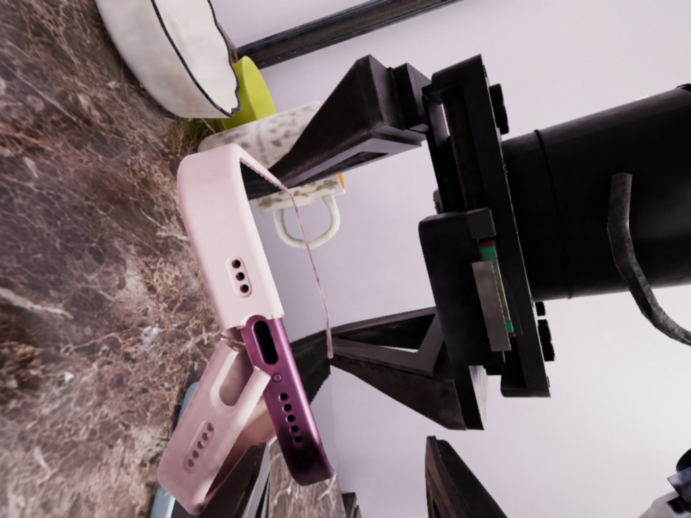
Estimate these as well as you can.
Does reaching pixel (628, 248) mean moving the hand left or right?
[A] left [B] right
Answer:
B
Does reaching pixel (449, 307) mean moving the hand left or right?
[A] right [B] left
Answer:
A
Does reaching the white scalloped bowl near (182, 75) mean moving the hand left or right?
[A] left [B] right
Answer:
A
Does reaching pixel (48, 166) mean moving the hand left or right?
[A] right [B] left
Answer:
B
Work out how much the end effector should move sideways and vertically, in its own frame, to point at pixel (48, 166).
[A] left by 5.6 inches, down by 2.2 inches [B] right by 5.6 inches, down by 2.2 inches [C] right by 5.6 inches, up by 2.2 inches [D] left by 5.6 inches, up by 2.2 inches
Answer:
D
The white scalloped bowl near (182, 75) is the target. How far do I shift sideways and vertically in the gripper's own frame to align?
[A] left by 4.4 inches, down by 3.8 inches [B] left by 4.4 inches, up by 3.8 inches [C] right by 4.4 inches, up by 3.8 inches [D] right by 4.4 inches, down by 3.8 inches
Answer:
B
